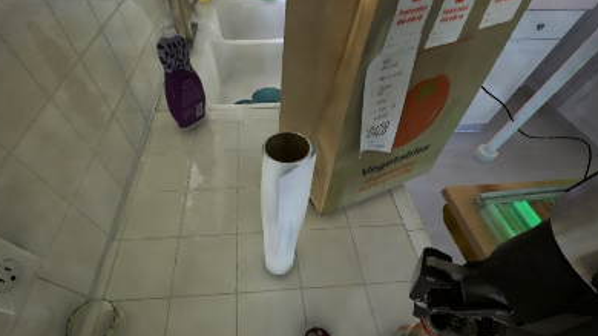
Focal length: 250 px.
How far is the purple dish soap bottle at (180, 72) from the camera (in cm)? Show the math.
Physical size ~ 6.9 cm
Opposite edges: (164, 77), (194, 69)
Size in pixels = sqrt((194 - 164)**2 + (77 - 69)**2) = 31 px
Distance from the camera = focal length * physical size / size in pixels = 250 * 6.9 / 31 = 55.6 cm
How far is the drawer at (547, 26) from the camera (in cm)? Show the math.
Physical size ~ 17.1 cm
Opposite edges: (547, 9), (547, 38)
Size in pixels = 38 - 9 = 29 px
Distance from the camera = focal length * physical size / size in pixels = 250 * 17.1 / 29 = 147.4 cm
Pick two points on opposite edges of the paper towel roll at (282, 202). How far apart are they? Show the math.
Physical size ~ 5.5 cm
Opposite edges: (260, 202), (308, 204)
Size in pixels = sqrt((308 - 260)**2 + (204 - 202)**2) = 48 px
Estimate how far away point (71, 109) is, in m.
0.40
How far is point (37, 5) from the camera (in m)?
0.34
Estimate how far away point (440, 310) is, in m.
0.23
